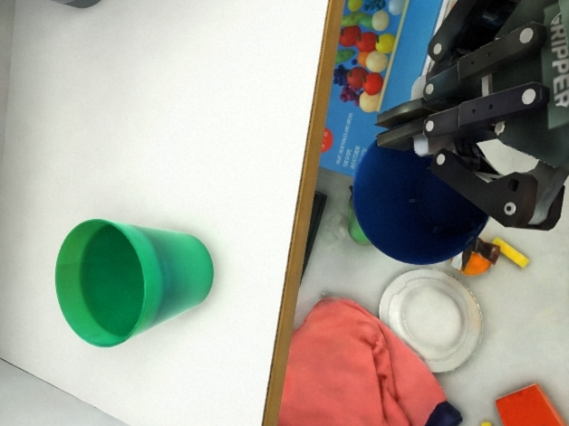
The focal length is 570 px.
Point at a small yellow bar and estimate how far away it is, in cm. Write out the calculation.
Location: (512, 254)
Endpoints: (493, 240), (526, 264)
Size in pixels = √((526 − 493)² + (264 − 240)²) = 41 px
True size ≈ 5.2 cm
Depth = focal length × true size ÷ size in pixels = 570 × 5.2 ÷ 41 = 72.3 cm
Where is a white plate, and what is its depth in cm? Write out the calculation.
Location: (435, 336)
Endpoints: (396, 276), (473, 354)
Size in pixels = √((473 − 396)² + (354 − 276)²) = 110 px
True size ≈ 15.3 cm
Depth = focal length × true size ÷ size in pixels = 570 × 15.3 ÷ 110 = 79.3 cm
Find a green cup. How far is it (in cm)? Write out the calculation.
Location: (121, 295)
Endpoints: (58, 304), (194, 236)
Size in pixels = √((194 − 58)² + (304 − 236)²) = 152 px
True size ≈ 9.7 cm
Depth = focal length × true size ÷ size in pixels = 570 × 9.7 ÷ 152 = 36.4 cm
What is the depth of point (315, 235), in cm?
94.3
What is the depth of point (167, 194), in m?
0.42
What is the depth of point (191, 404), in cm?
41.8
